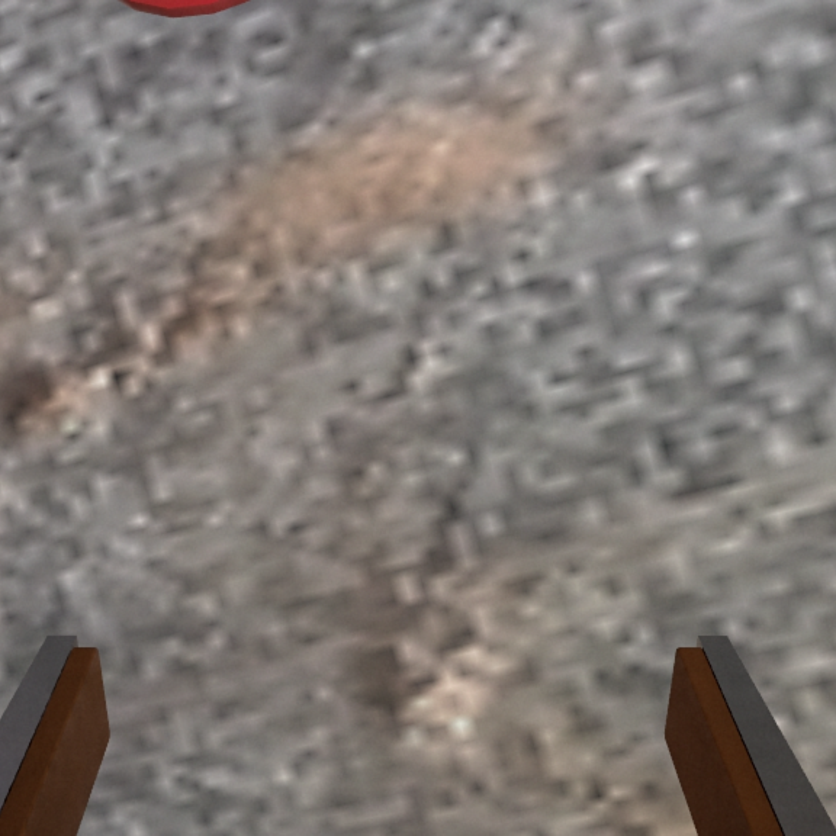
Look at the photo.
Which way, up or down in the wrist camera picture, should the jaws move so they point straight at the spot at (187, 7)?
up
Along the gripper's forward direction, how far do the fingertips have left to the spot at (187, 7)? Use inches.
2.2
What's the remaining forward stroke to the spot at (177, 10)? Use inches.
2.2
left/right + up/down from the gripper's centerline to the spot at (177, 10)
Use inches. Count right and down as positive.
-1.2, -3.1
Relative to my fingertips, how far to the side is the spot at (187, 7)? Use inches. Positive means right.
-1.1
